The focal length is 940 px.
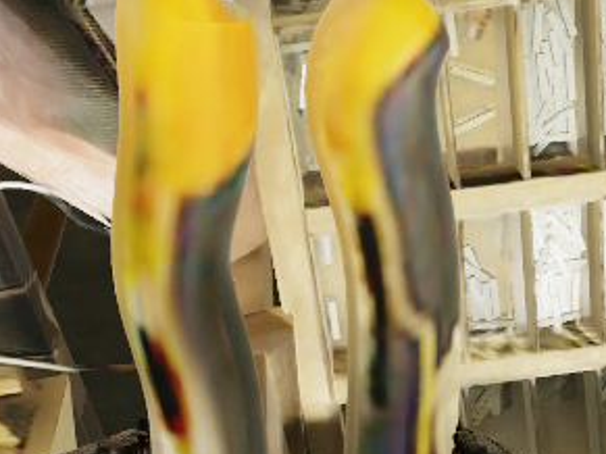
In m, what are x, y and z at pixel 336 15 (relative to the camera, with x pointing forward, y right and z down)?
(0.127, 0.005, -0.028)

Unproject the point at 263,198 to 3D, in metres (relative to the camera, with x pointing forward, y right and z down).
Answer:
(0.465, -0.019, -0.013)

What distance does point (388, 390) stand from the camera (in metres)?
0.145

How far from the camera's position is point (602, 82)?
0.445 metres

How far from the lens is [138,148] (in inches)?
5.05

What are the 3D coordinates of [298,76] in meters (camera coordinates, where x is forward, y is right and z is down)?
(0.471, -0.002, -0.074)

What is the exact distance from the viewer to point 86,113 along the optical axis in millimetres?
520

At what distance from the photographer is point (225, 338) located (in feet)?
0.475

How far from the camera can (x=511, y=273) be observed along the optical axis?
0.509 meters

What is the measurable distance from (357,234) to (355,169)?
1.0cm

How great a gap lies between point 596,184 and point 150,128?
1.231 ft

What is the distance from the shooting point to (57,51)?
575 mm

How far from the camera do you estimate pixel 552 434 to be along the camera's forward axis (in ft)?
1.795

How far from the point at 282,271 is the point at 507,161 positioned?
130 mm

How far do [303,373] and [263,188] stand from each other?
0.106 m

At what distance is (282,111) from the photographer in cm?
44.9

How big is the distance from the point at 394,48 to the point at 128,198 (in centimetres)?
4.2
